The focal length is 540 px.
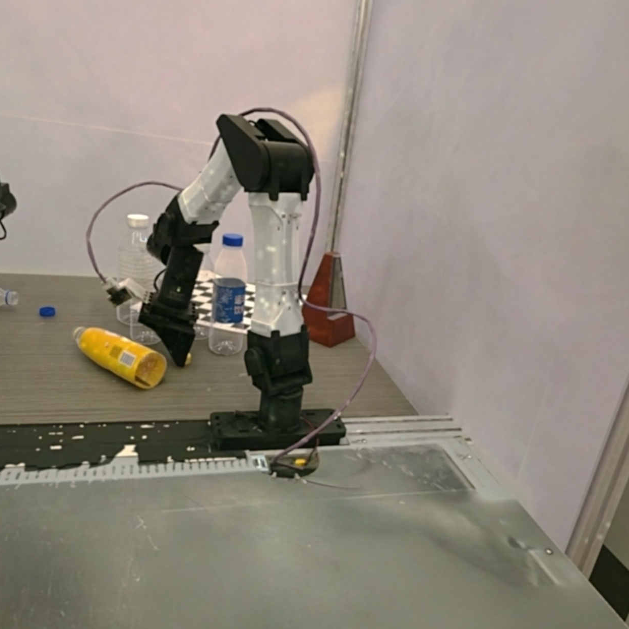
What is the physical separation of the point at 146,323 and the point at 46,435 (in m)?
0.252

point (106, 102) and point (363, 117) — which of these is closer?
point (106, 102)

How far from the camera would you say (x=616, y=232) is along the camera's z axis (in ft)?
2.013

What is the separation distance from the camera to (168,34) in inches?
50.29

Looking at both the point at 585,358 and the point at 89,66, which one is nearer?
the point at 585,358

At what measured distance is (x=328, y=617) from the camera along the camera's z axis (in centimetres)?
53.1

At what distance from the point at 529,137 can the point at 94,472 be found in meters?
0.736

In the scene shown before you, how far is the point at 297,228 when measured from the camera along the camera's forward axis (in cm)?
74.4

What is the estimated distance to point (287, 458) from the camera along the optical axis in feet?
2.545

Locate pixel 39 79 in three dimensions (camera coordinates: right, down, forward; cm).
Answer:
(-63.0, -53.8, 124.3)

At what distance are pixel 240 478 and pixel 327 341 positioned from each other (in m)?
0.490

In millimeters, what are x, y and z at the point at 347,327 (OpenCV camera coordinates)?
(73, 29, 1201)

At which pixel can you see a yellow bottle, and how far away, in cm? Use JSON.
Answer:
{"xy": [128, 356], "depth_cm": 88.7}

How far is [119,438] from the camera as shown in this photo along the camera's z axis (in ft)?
2.505

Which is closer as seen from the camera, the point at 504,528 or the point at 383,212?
the point at 504,528

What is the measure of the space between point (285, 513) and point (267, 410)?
0.521 feet

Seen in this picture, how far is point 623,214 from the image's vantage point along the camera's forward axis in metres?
0.605

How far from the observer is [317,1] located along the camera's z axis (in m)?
1.334
